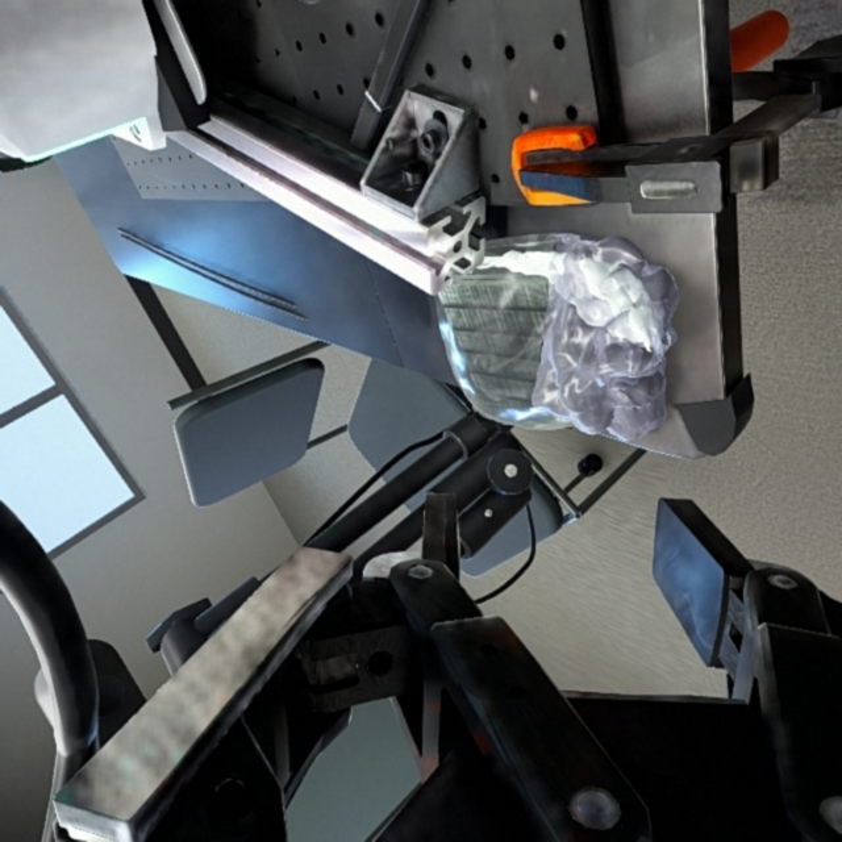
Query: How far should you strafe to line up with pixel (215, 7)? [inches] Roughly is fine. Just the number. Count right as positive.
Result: -7
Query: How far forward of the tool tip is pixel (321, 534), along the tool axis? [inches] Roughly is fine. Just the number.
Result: 8
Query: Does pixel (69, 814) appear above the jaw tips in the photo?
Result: No.
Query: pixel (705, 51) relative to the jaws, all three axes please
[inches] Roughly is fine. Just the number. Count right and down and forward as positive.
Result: [+2, -5, +4]
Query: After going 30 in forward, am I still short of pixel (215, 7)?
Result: No.
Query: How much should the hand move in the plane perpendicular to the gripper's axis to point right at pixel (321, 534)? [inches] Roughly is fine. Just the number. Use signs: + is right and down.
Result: [-4, +4]
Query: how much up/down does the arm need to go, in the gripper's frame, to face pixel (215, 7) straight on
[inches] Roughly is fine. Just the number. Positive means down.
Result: -8
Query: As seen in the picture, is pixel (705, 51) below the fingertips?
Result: No.
